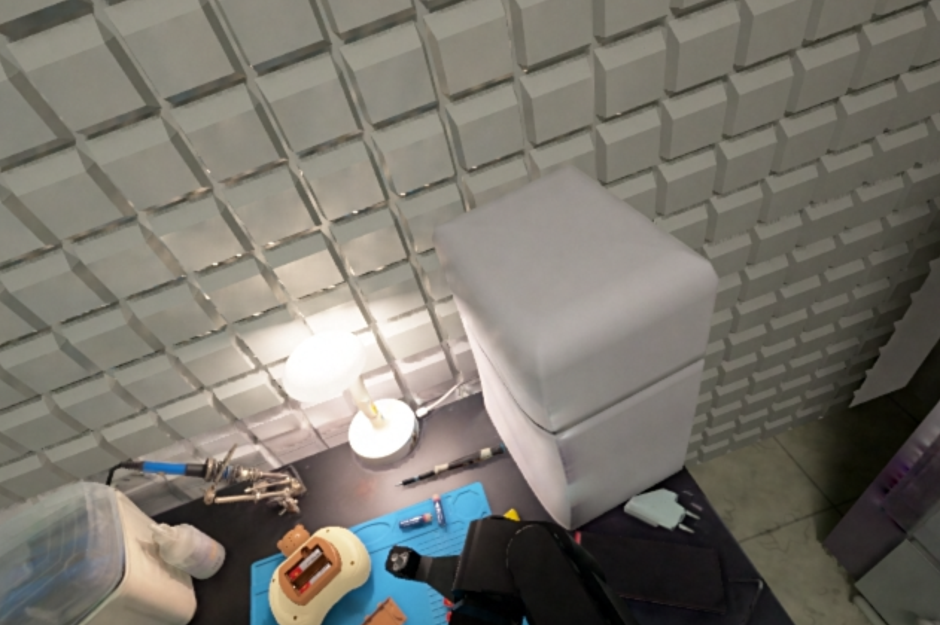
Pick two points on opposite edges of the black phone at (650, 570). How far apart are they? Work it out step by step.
True size ≈ 6.4 cm
Edge pixels: (646, 600), (655, 541)
Size in pixels = sqrt((655 - 646)^2 + (600 - 541)^2) = 60 px
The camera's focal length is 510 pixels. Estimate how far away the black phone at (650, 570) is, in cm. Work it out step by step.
Distance from the camera = focal length * true size / size in pixels = 510 * 6.4 / 60 = 54.4 cm
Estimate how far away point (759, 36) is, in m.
0.55
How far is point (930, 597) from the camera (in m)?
0.87
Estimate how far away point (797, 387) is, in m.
1.14
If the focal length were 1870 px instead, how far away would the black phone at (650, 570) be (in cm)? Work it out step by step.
Distance from the camera = focal length * true size / size in pixels = 1870 * 6.4 / 60 = 199.5 cm
